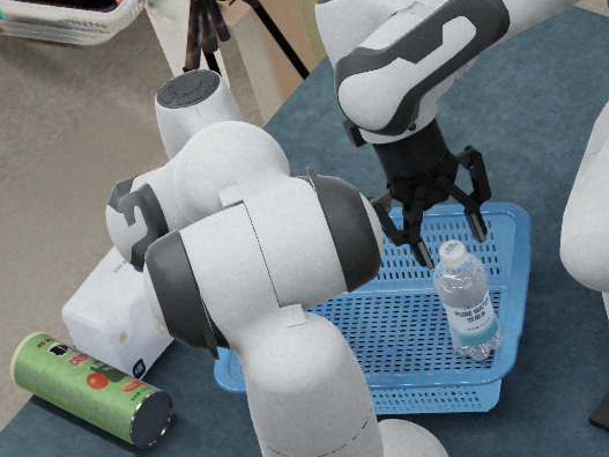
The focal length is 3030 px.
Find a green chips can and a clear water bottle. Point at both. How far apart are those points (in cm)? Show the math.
Green chips can: at (105, 393), depth ≈ 347.3 cm
Clear water bottle: at (469, 304), depth ≈ 339.4 cm
Offset in the image plane ≈ 42.7 cm
Depth offset = 347.3 − 339.4 = 7.9 cm
Distance = √(offset in the image plane² + depth offset²) = √(42.7² + 7.9²) = 43.4 cm
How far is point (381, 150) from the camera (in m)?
3.286
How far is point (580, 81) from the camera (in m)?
3.748
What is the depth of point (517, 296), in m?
3.392
